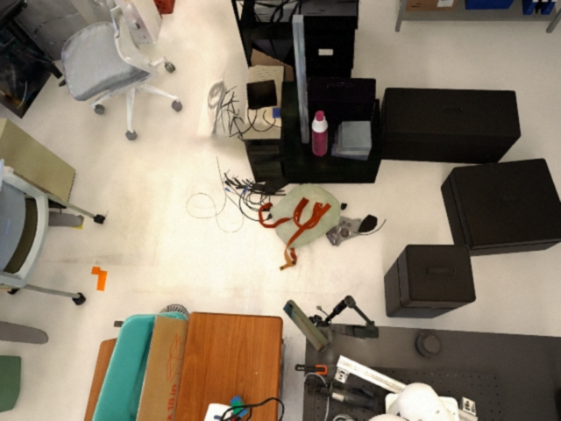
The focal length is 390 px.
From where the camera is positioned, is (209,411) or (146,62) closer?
(209,411)

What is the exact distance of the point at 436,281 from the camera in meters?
1.530

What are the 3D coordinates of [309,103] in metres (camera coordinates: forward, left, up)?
(1.978, -0.148, 0.538)

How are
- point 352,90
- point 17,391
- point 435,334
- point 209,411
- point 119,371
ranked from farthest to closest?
point 17,391
point 352,90
point 119,371
point 435,334
point 209,411

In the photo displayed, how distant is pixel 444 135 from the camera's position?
210.2cm

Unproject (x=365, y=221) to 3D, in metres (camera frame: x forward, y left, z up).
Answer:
(2.276, -0.491, -0.064)

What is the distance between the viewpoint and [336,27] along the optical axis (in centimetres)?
205.7

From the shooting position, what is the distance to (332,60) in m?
2.332

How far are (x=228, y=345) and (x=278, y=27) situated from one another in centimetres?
162.5

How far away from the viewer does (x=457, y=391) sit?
51.43 inches

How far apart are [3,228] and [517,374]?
85.95 inches

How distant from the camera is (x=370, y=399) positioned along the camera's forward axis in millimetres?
1282

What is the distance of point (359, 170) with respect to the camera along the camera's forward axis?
2159 millimetres

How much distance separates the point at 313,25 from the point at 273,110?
0.509 m

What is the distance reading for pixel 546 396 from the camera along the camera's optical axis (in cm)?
127.9

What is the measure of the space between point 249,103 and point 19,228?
4.165ft

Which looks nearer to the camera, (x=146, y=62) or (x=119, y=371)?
(x=119, y=371)
